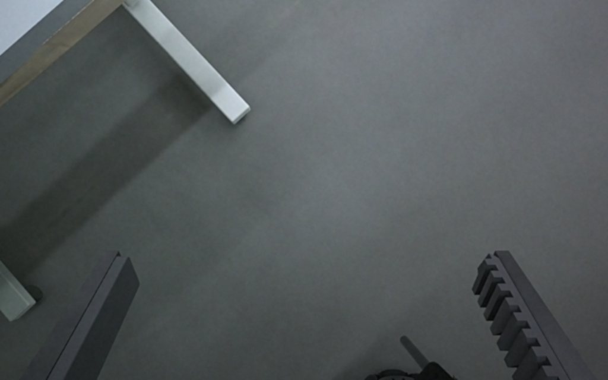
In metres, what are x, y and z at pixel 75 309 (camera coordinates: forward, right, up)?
(0.081, -0.051, -0.026)

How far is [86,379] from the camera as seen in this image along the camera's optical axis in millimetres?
76

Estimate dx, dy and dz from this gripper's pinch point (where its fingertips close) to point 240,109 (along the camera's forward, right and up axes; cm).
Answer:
(79.4, -15.7, 21.8)

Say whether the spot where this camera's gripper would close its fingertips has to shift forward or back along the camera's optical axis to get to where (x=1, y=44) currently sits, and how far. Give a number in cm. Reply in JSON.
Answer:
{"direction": "forward", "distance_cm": 20.9}

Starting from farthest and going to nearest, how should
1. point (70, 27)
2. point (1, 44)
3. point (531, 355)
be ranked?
1. point (70, 27)
2. point (1, 44)
3. point (531, 355)

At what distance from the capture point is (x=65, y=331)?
7.7cm

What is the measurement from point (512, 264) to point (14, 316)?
108.7 cm

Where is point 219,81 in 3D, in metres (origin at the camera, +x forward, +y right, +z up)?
(0.898, -0.206, 0.268)

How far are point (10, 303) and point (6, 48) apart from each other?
2.613 feet

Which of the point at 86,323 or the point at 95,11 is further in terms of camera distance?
the point at 95,11

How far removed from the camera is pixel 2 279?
2.812 feet

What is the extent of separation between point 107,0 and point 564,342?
0.41 m

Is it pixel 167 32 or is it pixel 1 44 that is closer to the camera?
pixel 1 44

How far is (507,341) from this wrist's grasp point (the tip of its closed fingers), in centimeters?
5.0

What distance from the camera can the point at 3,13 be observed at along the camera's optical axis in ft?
1.01

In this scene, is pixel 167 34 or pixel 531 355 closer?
pixel 531 355

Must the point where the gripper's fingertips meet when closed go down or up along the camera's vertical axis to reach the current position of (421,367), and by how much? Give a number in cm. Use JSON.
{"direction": "down", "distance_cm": 29.3}

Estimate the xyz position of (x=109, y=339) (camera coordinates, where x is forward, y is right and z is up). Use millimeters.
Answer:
(85, -45, -35)

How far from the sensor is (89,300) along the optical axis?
3.27 inches

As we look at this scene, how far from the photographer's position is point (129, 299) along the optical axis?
0.313 feet

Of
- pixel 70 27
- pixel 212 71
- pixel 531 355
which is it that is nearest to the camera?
pixel 531 355

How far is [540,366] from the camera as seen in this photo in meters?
0.07

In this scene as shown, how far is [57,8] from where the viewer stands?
0.31 m

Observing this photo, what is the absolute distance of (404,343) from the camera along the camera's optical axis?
29.84 inches
